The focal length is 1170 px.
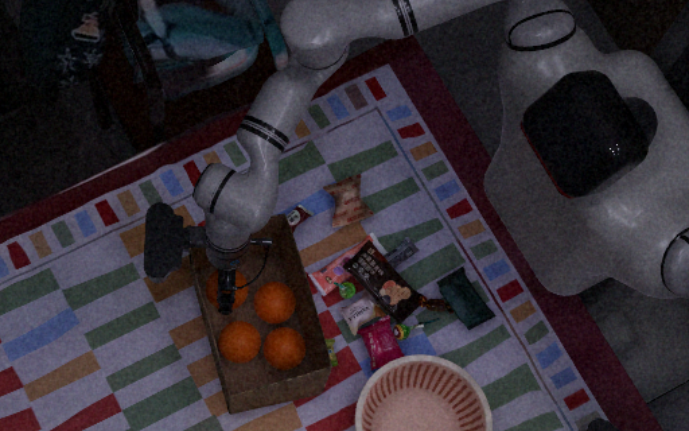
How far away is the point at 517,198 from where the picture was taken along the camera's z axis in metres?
1.478

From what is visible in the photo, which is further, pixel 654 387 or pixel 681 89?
pixel 654 387

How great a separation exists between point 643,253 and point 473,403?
17.49 inches

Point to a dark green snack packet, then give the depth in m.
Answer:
(459, 303), 1.760 m

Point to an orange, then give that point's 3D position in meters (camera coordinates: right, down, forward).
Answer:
(232, 348), at (-0.160, 0.188, 1.648)

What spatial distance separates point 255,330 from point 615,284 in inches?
22.25

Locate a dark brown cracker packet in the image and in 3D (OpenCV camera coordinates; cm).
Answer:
(374, 278), at (4.5, 9.3, 174.3)

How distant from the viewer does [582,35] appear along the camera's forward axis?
139.0 centimetres

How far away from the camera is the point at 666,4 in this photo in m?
2.572

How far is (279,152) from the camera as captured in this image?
4.413 feet

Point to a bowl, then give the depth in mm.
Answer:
(425, 419), 1698 mm

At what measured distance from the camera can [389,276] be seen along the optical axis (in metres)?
1.750

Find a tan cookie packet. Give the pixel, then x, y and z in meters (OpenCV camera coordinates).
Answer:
(349, 190), at (0.007, -0.038, 1.778)

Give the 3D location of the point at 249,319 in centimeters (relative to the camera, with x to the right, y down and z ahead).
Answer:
(-14.1, 15.5, 172.4)

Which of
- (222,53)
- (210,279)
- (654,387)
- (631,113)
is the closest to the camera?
(631,113)

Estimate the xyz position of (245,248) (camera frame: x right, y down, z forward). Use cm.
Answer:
(-12.4, 4.1, 146.2)

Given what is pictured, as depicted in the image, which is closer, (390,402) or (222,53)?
(390,402)

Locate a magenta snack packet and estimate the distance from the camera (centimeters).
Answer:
[385,348], 170.7 centimeters

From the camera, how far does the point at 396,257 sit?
1772 millimetres

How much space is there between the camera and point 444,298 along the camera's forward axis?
176.4cm

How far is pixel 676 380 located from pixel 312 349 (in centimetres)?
87.7

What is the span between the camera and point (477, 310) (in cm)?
176.2

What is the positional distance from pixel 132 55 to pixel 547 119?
1.063 metres
